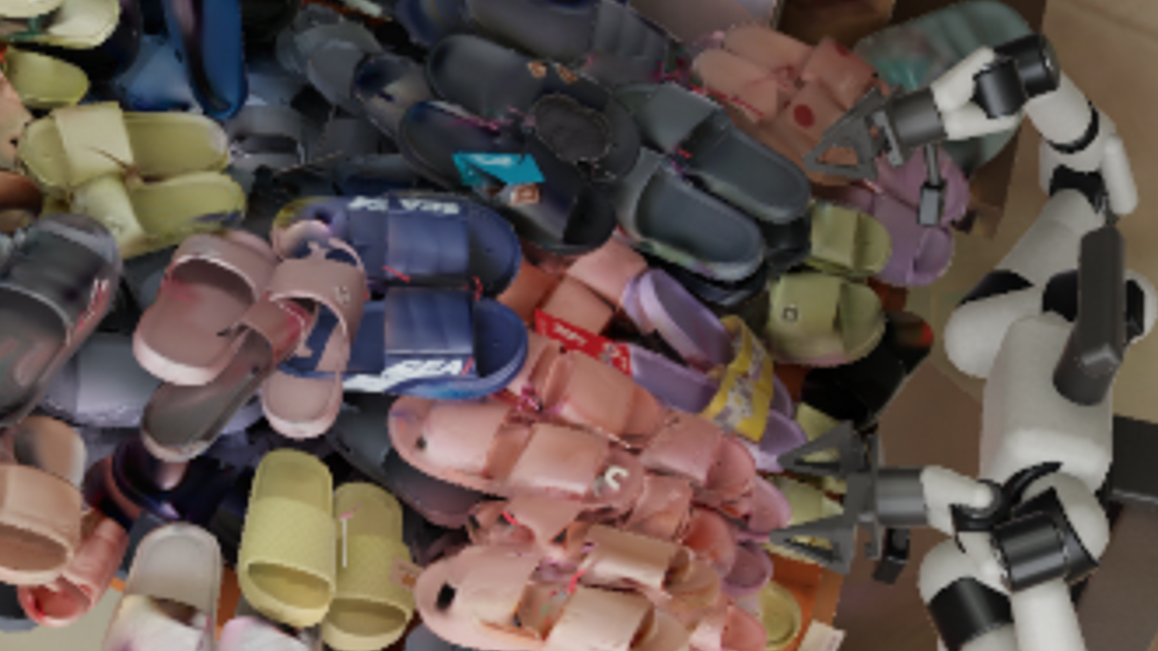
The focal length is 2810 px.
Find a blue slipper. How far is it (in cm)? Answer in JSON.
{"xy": [204, 57], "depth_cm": 325.7}
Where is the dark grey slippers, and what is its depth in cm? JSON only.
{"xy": [680, 145], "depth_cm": 325.8}
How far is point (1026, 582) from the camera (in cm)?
255.5
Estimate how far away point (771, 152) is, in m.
3.313
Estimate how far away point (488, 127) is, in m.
3.161
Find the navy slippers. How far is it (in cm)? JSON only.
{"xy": [428, 313], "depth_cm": 300.5}
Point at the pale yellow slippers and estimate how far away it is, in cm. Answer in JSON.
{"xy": [127, 183], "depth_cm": 315.6}
